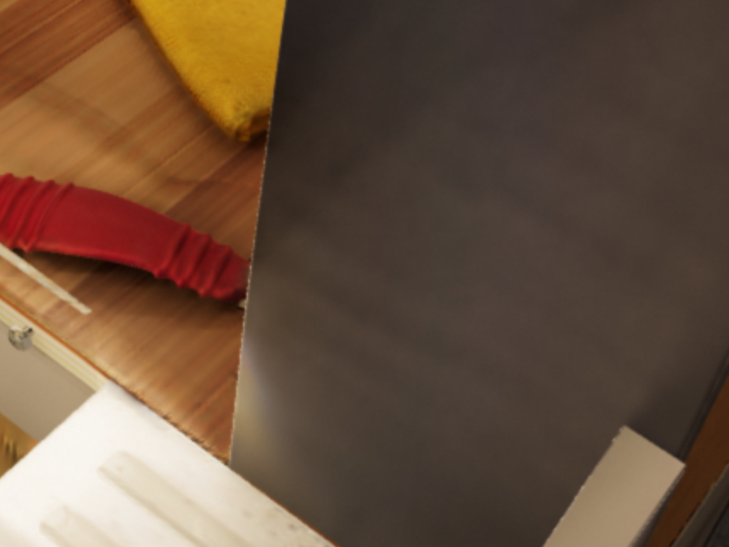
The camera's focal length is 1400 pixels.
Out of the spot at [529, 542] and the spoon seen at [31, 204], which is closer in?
the spot at [529, 542]
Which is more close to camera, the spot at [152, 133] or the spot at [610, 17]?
the spot at [610, 17]
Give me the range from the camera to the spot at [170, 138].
387 millimeters
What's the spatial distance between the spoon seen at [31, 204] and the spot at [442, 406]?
143 millimeters
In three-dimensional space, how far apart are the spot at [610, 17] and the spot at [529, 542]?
121 millimeters
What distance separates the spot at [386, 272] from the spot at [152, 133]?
168 millimeters
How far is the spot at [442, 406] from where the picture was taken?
253 millimeters
